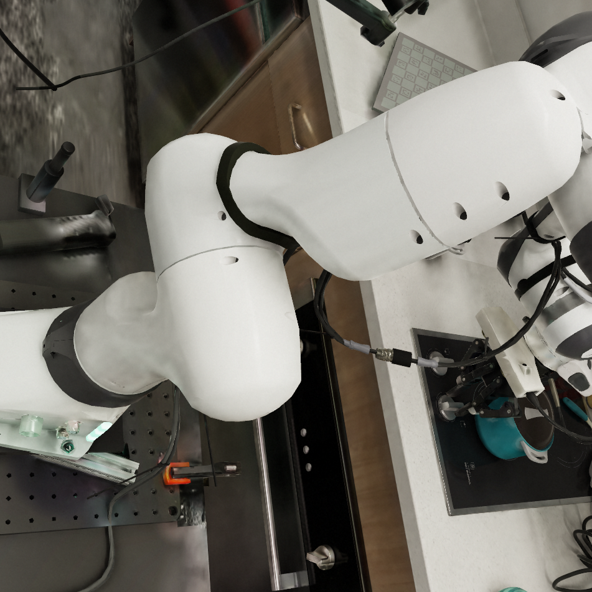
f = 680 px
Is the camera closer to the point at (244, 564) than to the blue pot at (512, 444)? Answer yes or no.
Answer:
No.
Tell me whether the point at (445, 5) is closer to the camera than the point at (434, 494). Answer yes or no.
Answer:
No.
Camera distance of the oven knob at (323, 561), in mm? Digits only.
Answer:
1066
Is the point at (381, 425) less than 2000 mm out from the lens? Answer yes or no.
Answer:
Yes.
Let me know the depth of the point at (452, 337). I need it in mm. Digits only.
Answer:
1178
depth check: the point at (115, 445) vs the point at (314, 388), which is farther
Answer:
point at (314, 388)
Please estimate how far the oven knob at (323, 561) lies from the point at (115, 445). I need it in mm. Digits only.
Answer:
432
